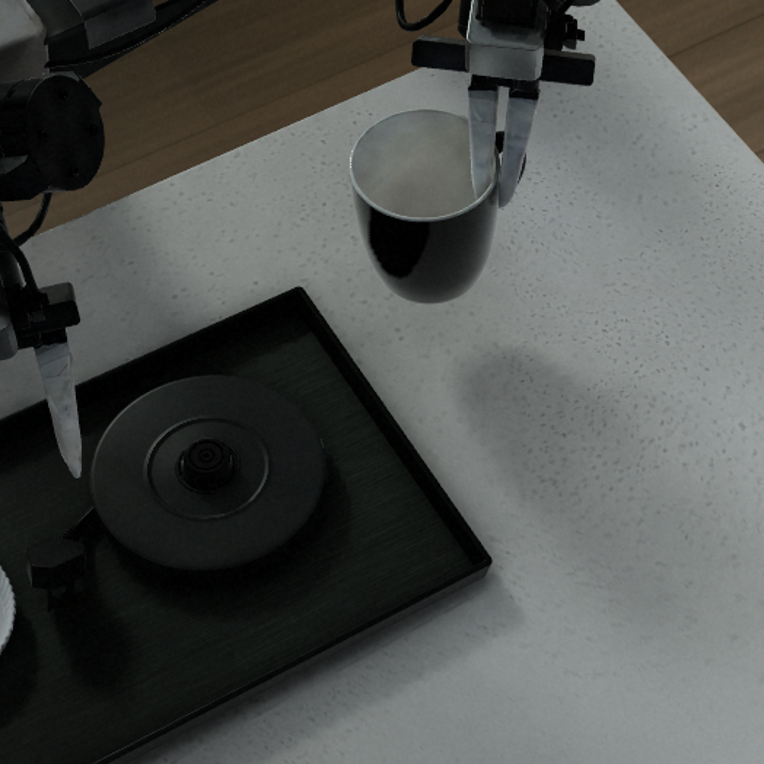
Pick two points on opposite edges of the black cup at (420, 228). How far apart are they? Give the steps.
Real size ≈ 12.1 cm
Opposite edges: (416, 302), (429, 107)
Size in pixels = √((429 − 416)² + (302 − 107)²) = 195 px
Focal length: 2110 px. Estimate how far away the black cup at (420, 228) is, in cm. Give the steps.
Depth = focal length × real size ÷ size in pixels = 2110 × 12.1 ÷ 195 = 130.9 cm
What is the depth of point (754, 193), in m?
1.47
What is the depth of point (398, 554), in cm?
128.1
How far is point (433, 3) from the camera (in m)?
2.72
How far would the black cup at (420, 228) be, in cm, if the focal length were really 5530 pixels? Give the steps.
Depth = focal length × real size ÷ size in pixels = 5530 × 12.1 ÷ 195 = 343.1 cm
